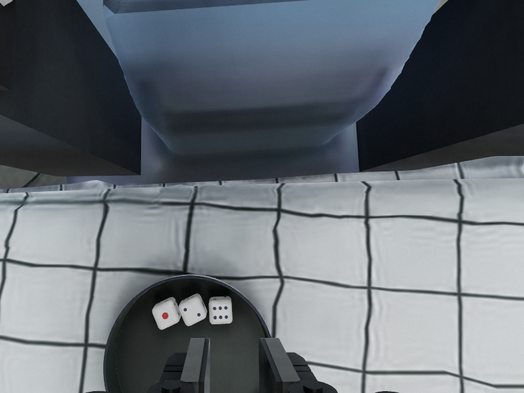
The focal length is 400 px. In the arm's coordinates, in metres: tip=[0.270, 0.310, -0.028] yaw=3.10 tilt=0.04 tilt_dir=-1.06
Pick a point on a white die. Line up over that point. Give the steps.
White die: pixel (161, 310)
Going straight down, the gripper lands at: (231, 321)
Offset right in the picture ~ -0.034 m
Offset up in the picture ~ 0.008 m
Picture right, in the arm's axes = (cos(yaw), sin(yaw)) = (cos(3.10), sin(3.10)) = (-0.999, 0.042)
Picture up, in the arm's axes = (-sin(yaw), cos(yaw)) = (-0.042, -0.999)
Move = offset right * picture right + offset up * picture up = -0.034 * (-0.999, 0.042) + 0.008 * (-0.042, -0.999) = (0.034, -0.009) m
New position = tip + move = (0.270, 0.310) + (0.034, -0.009) = (0.304, 0.301) m
Distance to move = sqrt(0.034**2 + (-0.009)**2) = 0.035 m
Already lined up (within 0.02 m)? 0.035 >= 0.02, so no
